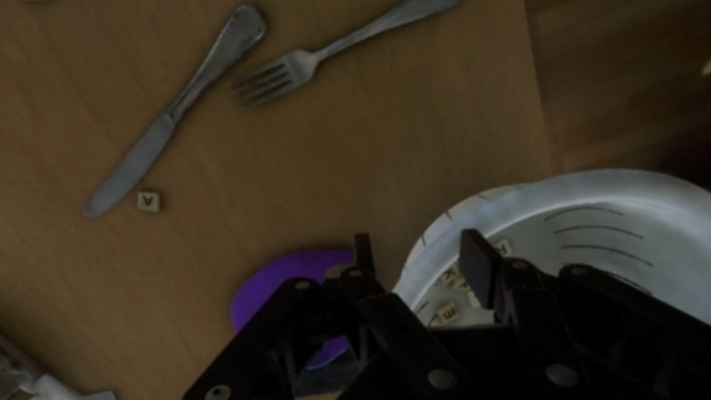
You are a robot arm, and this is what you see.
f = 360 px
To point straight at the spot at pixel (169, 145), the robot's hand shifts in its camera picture up.
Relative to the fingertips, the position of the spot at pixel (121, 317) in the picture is lower.
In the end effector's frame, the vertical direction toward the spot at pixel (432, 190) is down.
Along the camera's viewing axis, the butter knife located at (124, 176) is 338 mm out.
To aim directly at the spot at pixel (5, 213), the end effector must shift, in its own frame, down.
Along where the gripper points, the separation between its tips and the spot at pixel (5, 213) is 193 mm.
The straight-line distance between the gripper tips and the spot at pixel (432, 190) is 195 mm.
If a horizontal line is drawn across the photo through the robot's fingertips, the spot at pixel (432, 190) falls above it.
